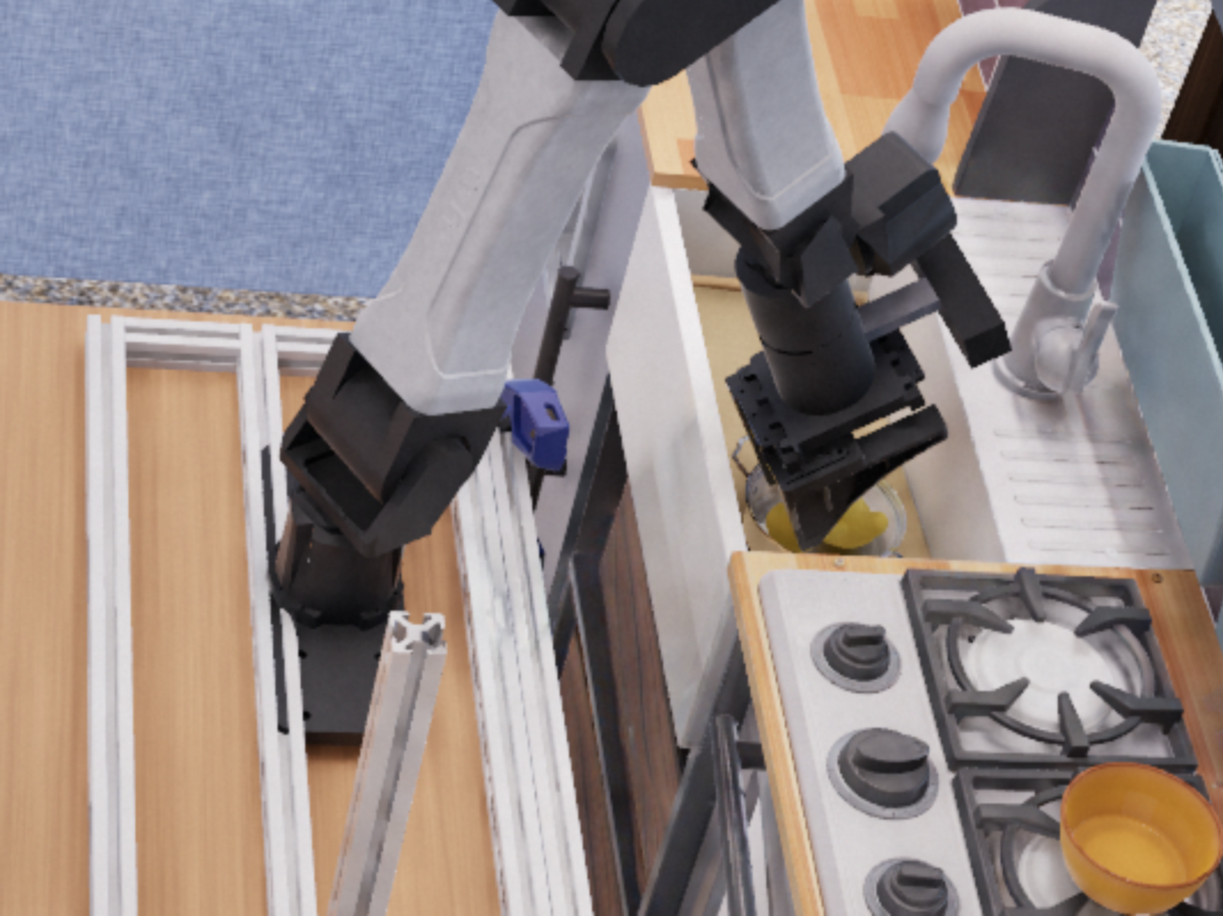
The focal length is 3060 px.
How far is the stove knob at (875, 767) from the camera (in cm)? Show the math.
Physical span: about 4.7 cm
Endpoints: (838, 767), (929, 767)
Span in the image = 929 - 838 = 91 px
Distance from the camera = focal length * physical span / span in the image = 3060 * 4.7 / 91 = 158.0 cm
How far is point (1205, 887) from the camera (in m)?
1.555
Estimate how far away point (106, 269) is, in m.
2.440
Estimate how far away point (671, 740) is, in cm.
189.3
